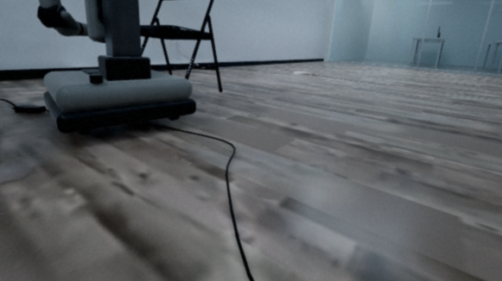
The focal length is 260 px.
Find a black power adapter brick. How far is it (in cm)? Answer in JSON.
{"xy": [33, 109], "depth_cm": 118.6}
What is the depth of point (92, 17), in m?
0.983
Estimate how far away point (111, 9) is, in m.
0.897
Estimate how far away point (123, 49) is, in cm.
95.1
